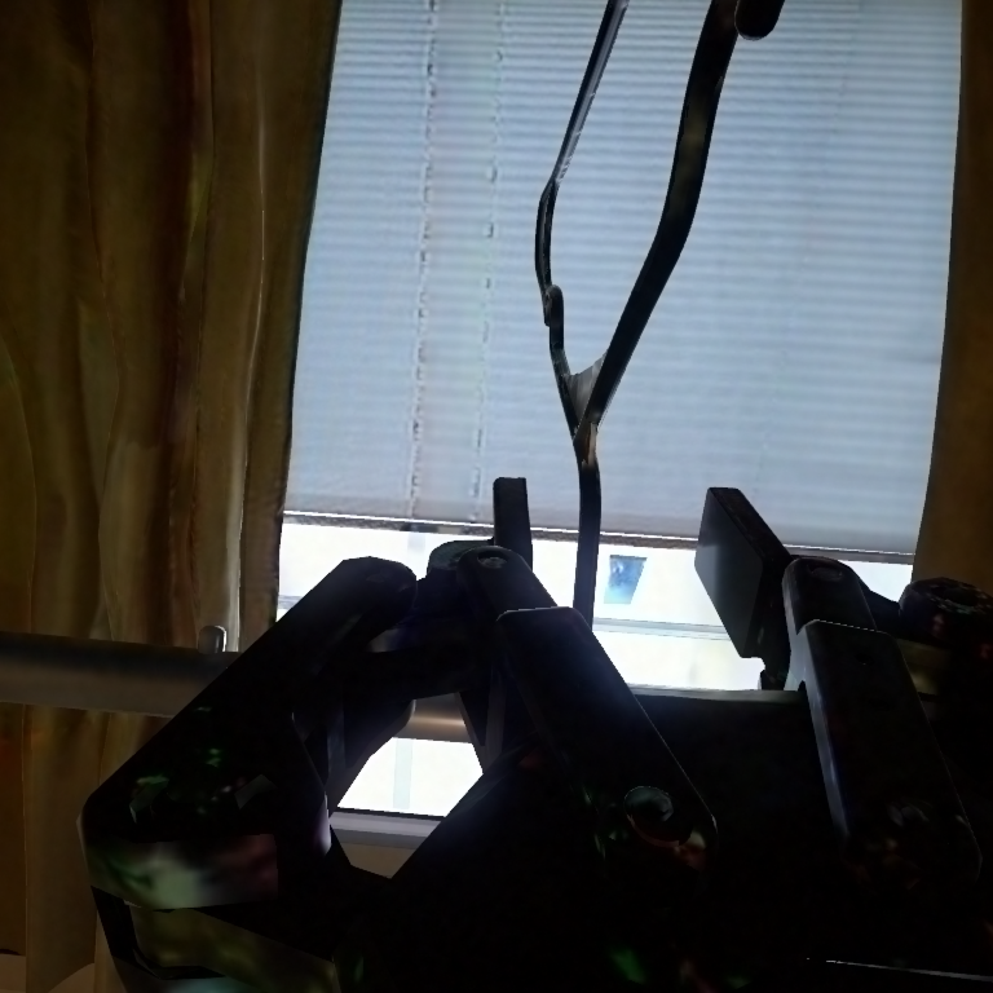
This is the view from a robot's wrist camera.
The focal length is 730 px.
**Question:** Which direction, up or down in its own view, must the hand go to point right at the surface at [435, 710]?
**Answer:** down

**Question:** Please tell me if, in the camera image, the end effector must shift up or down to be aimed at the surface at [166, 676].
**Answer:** down

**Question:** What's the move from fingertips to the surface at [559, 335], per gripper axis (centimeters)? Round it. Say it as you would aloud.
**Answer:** left zero centimetres, up one centimetre, forward fifteen centimetres

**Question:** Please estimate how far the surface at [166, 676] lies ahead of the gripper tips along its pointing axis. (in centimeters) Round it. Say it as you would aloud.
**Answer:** three centimetres

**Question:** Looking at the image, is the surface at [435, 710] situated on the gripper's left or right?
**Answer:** left

